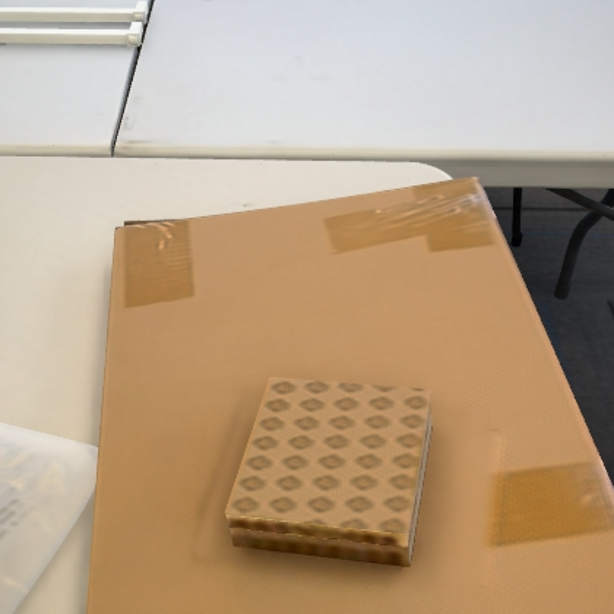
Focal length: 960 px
(1) Jaw opening for the square patterned cardboard at <374, 448>? In inches, please. Tell me briefly.
Solution: About 3.9 inches across.
(2) please estimate depth for the cardboard spacer block
In inches, please. Tell me briefly.
Solution: Around 20.8 inches.
(3) Estimate the distance between the camera and the square patterned cardboard at <374, 448>. In inches, please. Answer in a sentence.
Solution: I'd estimate 21.1 inches.
